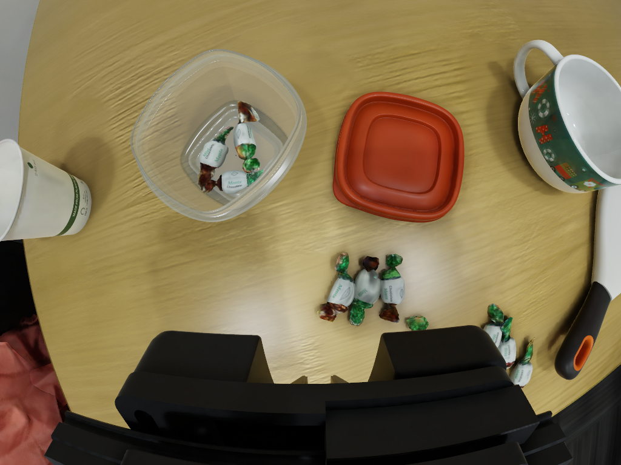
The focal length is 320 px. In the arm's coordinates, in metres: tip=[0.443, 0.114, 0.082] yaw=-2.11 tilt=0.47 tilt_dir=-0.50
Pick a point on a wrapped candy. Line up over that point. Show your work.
Wrapped candy: pixel (496, 332)
Going straight down, the gripper lands at: (320, 332)
Offset right in the image: about 0.157 m
Offset up in the image: about -0.009 m
Image right, in the arm's axes = (cos(yaw), sin(yaw)) = (cos(-2.11), sin(-2.11)) = (-0.513, -0.858)
Image up, in the arm's axes = (-sin(yaw), cos(yaw)) = (0.858, -0.513)
Move = offset right * image right + offset up * image up = 0.157 * (-0.513, -0.858) + (-0.009) * (0.858, -0.513) = (-0.088, -0.130) m
New position = tip + move = (0.443, 0.114) + (-0.088, -0.130) = (0.355, -0.016) m
Length of the move = sqrt((-0.088)^2 + (-0.130)^2) = 0.157 m
Already lined up (within 0.02 m)? 0.157 >= 0.02, so no
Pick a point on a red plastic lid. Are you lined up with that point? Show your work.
Red plastic lid: pixel (373, 158)
Going straight down, the gripper lands at: (320, 332)
Offset right in the image: about 0.048 m
Offset up in the image: about 0.145 m
Image right, in the arm's axes = (cos(yaw), sin(yaw)) = (cos(-2.11), sin(-2.11)) = (-0.513, -0.858)
Image up, in the arm's axes = (-sin(yaw), cos(yaw)) = (0.858, -0.513)
Move = offset right * image right + offset up * image up = 0.048 * (-0.513, -0.858) + 0.145 * (0.858, -0.513) = (0.100, -0.116) m
New position = tip + move = (0.443, 0.114) + (0.100, -0.116) = (0.543, -0.002) m
Length of the move = sqrt(0.100^2 + (-0.116)^2) = 0.153 m
Lined up (within 0.02 m)? 0.153 >= 0.02, so no
